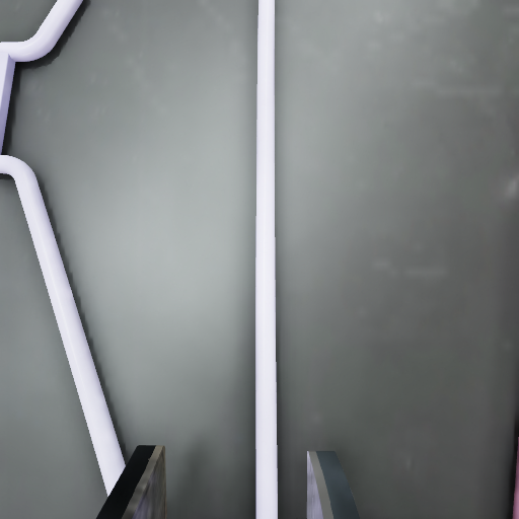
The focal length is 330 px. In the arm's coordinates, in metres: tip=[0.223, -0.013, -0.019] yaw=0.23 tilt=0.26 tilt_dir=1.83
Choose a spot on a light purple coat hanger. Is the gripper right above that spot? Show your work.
Light purple coat hanger: at (41, 234)
Going straight down, the gripper lands at: (243, 444)
Error right in the image ~ -0.074 m
Error up in the image ~ 0.072 m
Image right, in the arm's axes = (cos(yaw), sin(yaw)) = (cos(0.23), sin(0.23)) = (0.974, 0.228)
Image up, in the arm's axes = (-sin(yaw), cos(yaw)) = (-0.228, 0.974)
Move = error right * image right + error up * image up = -0.074 * (0.974, 0.228) + 0.072 * (-0.228, 0.974) = (-0.088, 0.053) m
New position = tip + move = (0.223, -0.013) + (-0.088, 0.053) = (0.135, 0.040) m
Length of the move = sqrt((-0.088)**2 + 0.053**2) = 0.103 m
Lined up (within 0.02 m)? 0.103 >= 0.02, so no
